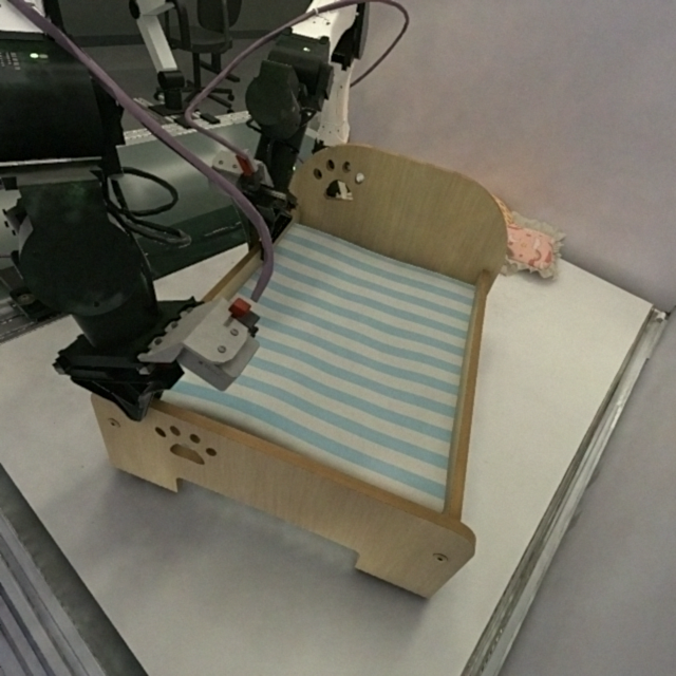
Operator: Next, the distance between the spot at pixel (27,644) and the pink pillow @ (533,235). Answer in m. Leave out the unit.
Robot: 1.101
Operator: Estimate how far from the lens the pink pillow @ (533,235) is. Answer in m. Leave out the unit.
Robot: 1.015
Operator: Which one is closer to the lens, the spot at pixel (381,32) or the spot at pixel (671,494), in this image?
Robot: spot at pixel (671,494)
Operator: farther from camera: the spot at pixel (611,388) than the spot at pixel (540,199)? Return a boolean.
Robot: false
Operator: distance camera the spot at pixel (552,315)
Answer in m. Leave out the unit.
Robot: 0.897
